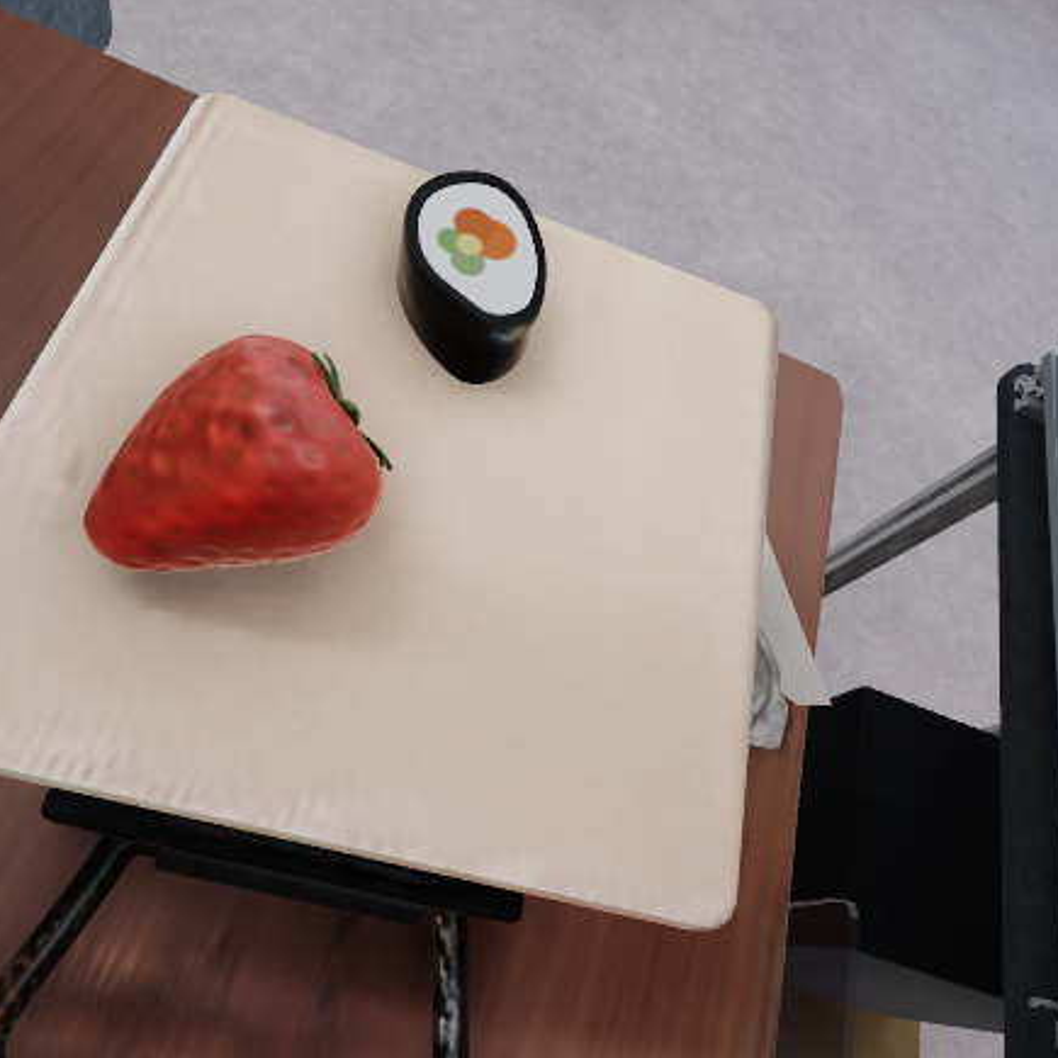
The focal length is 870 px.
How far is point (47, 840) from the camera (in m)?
0.22
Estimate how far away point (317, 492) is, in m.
0.13
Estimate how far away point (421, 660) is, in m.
0.16
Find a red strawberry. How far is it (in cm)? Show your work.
Position in the image: (271, 470)
Opposite edges: (95, 552), (353, 403)
Apparent span = √((353 − 95)² + (552 − 403)²) = 298 px
Physical span ≈ 4.8 cm
Distance = focal length × physical span / apparent span = 870 × 4.8 / 298 = 14.0 cm
